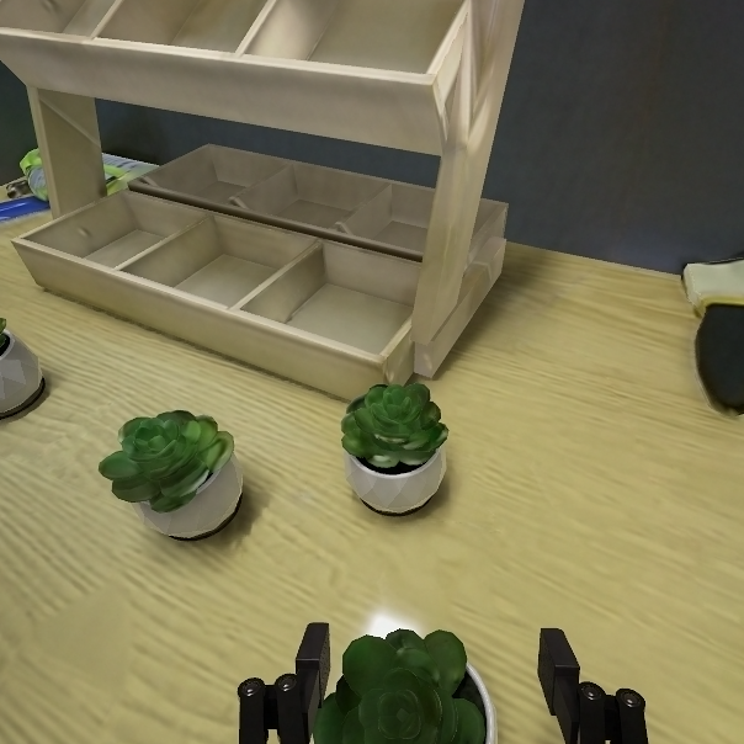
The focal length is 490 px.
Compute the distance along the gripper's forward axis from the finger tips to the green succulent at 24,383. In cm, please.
20.8 cm.

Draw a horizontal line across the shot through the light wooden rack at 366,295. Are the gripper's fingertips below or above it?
Below.

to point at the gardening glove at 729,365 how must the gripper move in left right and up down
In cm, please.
23.6 cm right, then 5.9 cm up.

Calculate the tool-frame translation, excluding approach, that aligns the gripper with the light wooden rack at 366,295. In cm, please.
5.3 cm left, then 10.9 cm up.

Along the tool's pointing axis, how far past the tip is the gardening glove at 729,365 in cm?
24.0 cm.

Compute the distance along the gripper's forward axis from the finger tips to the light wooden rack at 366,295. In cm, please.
32.8 cm.

